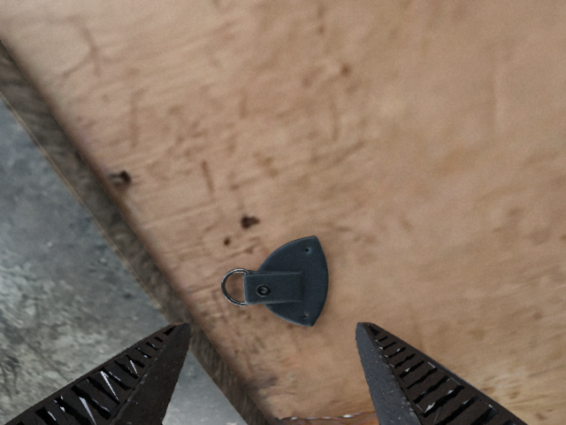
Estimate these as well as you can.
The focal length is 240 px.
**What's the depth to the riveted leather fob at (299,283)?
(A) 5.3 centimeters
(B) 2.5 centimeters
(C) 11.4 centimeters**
(C) 11.4 centimeters

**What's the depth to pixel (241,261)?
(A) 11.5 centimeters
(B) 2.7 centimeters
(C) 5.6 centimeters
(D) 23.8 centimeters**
(A) 11.5 centimeters

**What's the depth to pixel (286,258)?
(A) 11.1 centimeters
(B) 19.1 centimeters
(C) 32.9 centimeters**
(A) 11.1 centimeters

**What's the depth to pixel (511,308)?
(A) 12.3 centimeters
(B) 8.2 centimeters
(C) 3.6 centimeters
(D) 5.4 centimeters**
(A) 12.3 centimeters

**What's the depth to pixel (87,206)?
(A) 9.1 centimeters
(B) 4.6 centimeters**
(A) 9.1 centimeters

